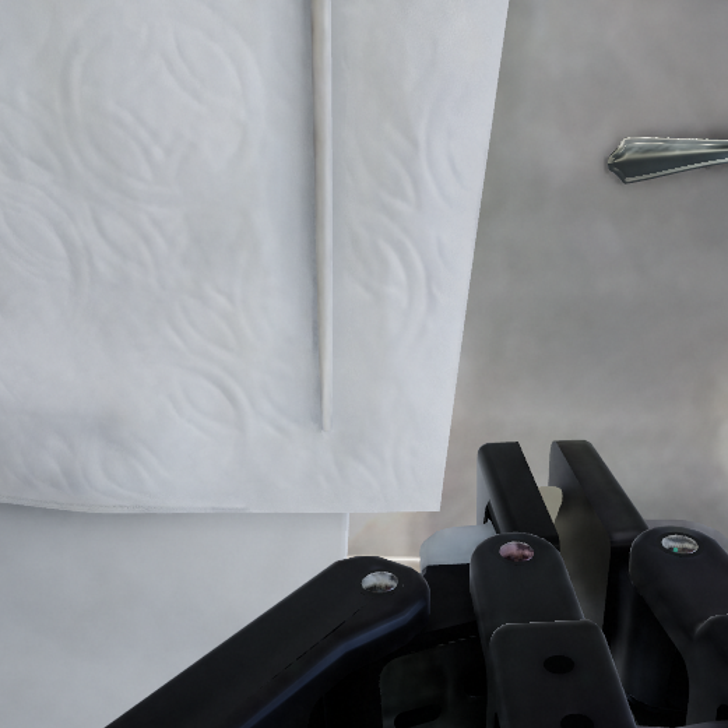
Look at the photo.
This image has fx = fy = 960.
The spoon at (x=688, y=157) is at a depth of 45.1 centimeters.
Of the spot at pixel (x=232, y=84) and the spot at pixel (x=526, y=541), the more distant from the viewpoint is the spot at pixel (x=232, y=84).
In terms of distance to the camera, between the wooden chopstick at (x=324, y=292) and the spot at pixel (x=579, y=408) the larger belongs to the spot at pixel (x=579, y=408).
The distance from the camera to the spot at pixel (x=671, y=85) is 44.1 centimeters.
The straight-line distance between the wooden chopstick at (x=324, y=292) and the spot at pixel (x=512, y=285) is 21.0 centimeters.
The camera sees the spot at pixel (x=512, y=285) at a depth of 48.4 centimeters.
